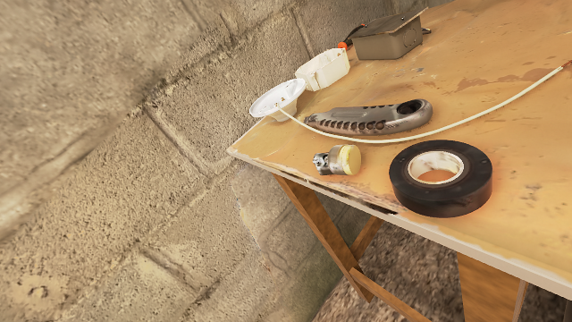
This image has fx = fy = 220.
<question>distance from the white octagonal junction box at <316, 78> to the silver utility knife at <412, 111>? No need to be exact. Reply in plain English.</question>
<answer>approx 21 cm</answer>
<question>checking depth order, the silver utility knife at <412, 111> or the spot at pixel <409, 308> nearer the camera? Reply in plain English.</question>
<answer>The silver utility knife at <412, 111> is closer.</answer>
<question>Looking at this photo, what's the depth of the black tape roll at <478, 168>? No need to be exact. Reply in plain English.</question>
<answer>It's roughly 14 cm from the lens.</answer>
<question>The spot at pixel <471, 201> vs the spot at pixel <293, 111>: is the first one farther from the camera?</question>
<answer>No</answer>
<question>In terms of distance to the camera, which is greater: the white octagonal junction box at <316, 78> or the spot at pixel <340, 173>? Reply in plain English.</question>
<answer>My answer is the white octagonal junction box at <316, 78>.</answer>
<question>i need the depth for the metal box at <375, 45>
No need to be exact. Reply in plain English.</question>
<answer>The camera is 36 cm from the metal box at <375, 45>.</answer>
